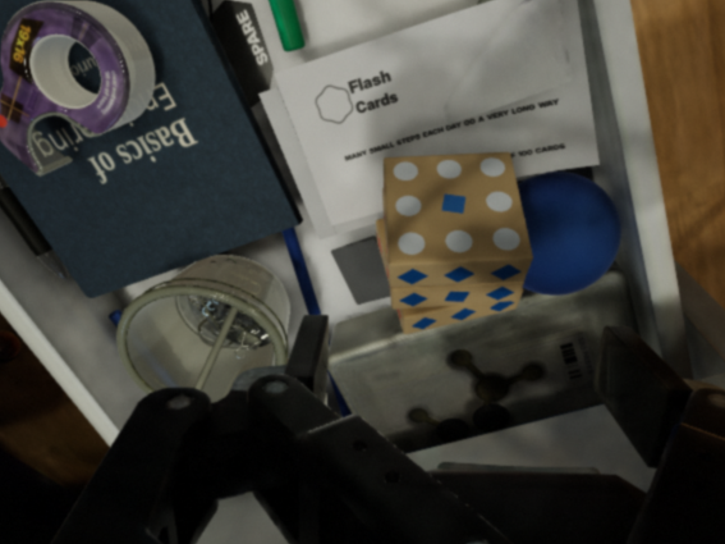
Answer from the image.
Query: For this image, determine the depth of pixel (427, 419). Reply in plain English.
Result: Depth: 318 millimeters.
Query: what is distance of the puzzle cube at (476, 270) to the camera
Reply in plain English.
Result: It's roughly 210 millimeters from the lens.
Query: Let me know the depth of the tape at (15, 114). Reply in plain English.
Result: Its depth is about 232 millimeters.
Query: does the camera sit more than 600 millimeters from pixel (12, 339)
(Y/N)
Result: Y
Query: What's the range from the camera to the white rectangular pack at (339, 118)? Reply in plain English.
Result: I'd estimate 247 millimeters.
